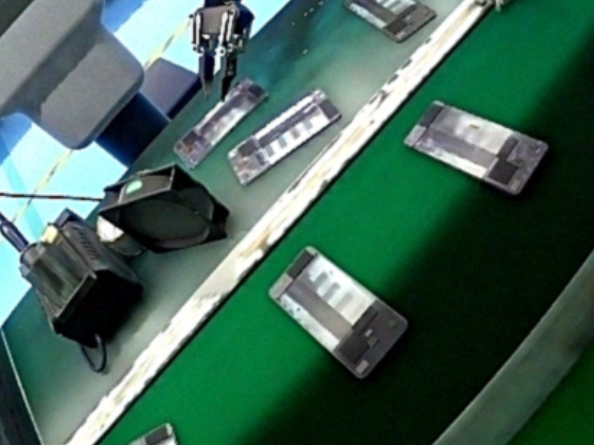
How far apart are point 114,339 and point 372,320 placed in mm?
369

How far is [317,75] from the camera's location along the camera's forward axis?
2.473ft

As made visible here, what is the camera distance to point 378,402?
49.9cm

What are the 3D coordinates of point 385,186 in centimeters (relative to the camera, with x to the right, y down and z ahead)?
(10.3, -4.2, 61.6)

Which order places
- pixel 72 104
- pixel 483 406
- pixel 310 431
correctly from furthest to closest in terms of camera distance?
1. pixel 72 104
2. pixel 310 431
3. pixel 483 406

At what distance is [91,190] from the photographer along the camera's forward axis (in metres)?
2.279

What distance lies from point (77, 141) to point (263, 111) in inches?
13.33

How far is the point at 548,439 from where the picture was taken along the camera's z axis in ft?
1.325

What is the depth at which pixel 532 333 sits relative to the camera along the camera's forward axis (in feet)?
1.484

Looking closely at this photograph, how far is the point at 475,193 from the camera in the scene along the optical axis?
55.7 cm

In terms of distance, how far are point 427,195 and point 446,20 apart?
0.274 metres

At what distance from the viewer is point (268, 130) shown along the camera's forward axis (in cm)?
74.0

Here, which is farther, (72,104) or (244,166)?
(72,104)

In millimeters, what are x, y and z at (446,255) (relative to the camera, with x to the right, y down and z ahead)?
(154, 34, 540)

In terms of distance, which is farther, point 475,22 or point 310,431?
point 475,22

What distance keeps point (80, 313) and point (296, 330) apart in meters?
0.293

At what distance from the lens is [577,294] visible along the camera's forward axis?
44.8 cm
